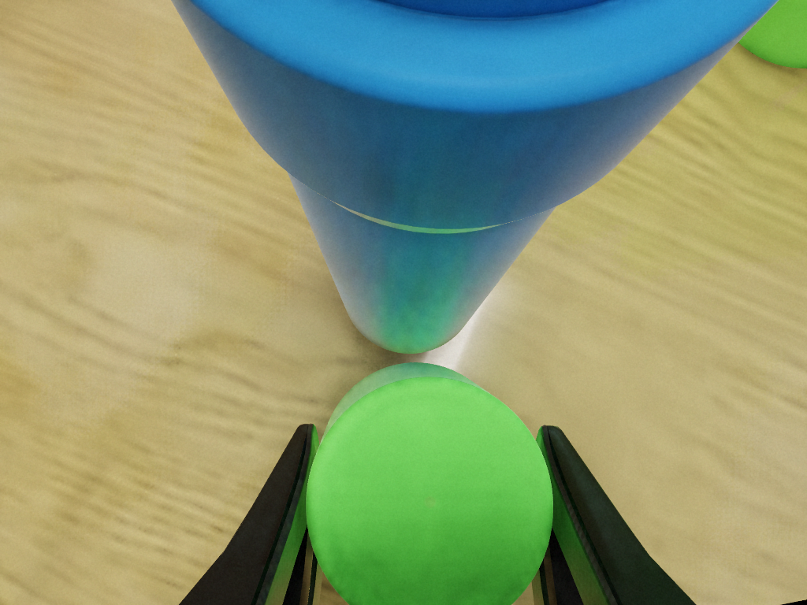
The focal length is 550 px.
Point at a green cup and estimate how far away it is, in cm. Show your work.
Pixel: (456, 525)
Endpoints: (307, 483), (550, 483)
Size in pixels = 550 - 307 = 243 px
True size ~ 4.2 cm
Distance = focal length * true size / size in pixels = 550 * 4.2 / 243 = 9.5 cm
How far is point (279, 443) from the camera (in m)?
0.178
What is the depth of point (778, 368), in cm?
18.7
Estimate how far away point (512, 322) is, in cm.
18.7
